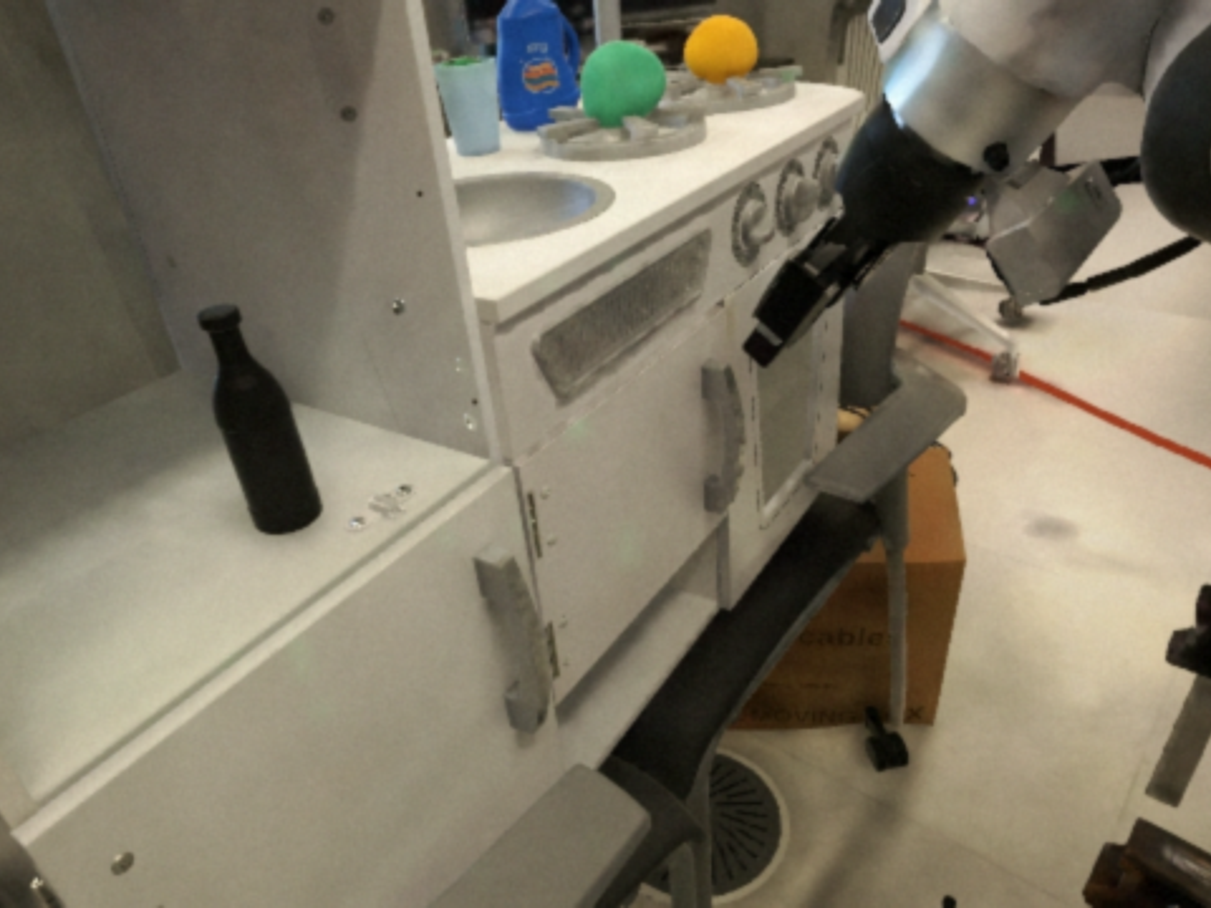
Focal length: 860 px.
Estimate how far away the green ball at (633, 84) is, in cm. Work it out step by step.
Actual span ≈ 6.3 cm
Edges: (580, 84), (665, 84)
Span in the image = 665 − 580 = 85 px
Depth = focal length × actual span / span in the image = 860 × 6.3 / 85 = 63.7 cm
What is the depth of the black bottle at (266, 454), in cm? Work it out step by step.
Actual span ≈ 9.8 cm
Edges: (225, 330), (293, 532)
Span in the image = √((293 − 225)² + (532 − 330)²) = 213 px
Depth = focal length × actual span / span in the image = 860 × 9.8 / 213 = 39.6 cm
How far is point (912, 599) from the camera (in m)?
1.127
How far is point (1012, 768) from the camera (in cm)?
117.3
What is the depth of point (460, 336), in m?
0.416
